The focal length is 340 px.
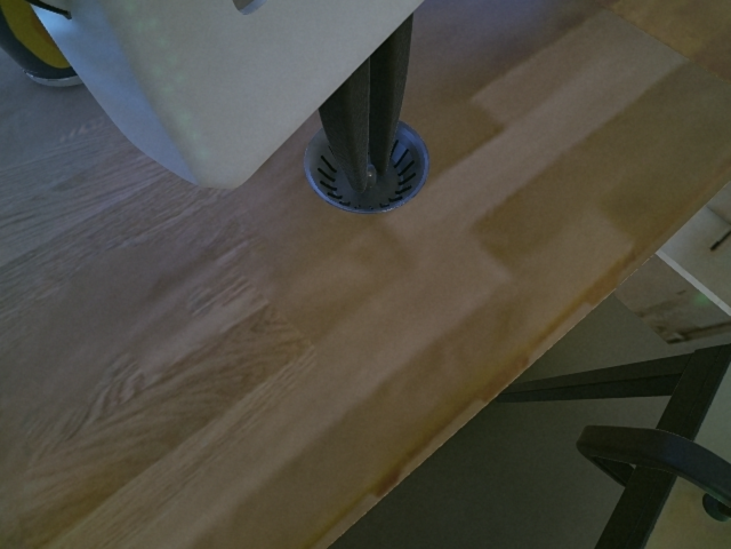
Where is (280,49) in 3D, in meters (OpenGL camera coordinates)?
(-0.022, 0.058, -0.087)

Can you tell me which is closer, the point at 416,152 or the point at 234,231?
the point at 416,152

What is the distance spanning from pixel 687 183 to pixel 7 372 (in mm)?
553

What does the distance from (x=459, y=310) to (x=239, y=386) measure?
166 millimetres

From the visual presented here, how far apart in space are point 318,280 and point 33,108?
340 mm

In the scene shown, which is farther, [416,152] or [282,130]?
[416,152]

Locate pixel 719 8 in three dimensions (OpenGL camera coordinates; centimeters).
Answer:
(39.7, 29.9, -37.9)

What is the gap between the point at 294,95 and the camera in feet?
0.328

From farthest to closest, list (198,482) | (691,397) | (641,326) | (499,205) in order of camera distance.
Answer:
(641,326) → (691,397) → (499,205) → (198,482)

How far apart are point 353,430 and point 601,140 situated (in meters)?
0.331

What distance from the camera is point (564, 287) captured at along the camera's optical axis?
257mm

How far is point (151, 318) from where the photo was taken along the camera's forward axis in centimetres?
25.0

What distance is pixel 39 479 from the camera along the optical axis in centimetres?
21.2

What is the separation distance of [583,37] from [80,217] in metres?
0.523

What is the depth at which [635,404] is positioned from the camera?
40.74 inches

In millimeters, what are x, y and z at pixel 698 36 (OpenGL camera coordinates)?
(358, 256, -362)

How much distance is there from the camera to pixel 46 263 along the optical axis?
0.267m

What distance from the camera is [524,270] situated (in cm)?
26.3

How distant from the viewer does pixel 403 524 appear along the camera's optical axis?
925 mm

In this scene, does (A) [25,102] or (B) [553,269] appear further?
(A) [25,102]

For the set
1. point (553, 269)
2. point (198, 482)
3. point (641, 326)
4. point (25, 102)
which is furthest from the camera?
point (641, 326)

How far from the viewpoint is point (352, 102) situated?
0.145 metres

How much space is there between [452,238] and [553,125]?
0.523 ft
